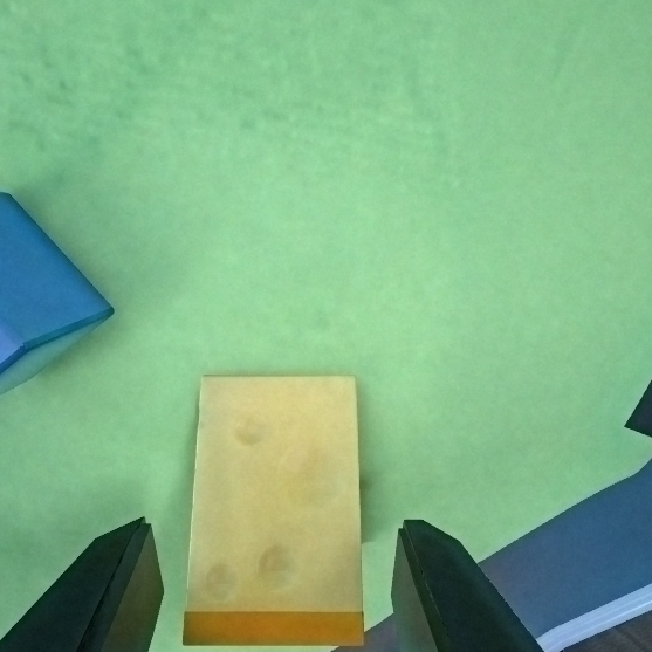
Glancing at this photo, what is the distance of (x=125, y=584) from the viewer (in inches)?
2.27

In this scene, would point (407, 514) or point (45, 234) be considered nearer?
point (45, 234)

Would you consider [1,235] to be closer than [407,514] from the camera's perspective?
Yes

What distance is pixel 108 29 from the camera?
0.07 m

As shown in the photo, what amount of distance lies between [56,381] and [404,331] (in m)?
0.08

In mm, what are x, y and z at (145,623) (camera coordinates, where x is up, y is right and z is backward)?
(-59, -36, -64)

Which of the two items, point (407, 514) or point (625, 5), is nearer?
point (625, 5)

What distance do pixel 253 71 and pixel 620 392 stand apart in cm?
10.5

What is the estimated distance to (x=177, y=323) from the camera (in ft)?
0.27

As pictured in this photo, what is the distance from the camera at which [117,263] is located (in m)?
0.08

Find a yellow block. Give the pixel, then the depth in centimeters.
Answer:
(303,567), 7.0 centimeters

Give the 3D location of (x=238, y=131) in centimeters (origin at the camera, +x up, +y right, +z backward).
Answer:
(3.6, -1.7, -7.5)

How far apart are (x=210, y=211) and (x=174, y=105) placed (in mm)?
19

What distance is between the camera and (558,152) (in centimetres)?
7.9

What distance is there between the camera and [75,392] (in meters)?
0.09

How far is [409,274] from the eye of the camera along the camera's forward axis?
0.271ft

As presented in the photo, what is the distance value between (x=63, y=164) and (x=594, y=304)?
0.375ft

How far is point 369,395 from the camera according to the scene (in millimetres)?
89
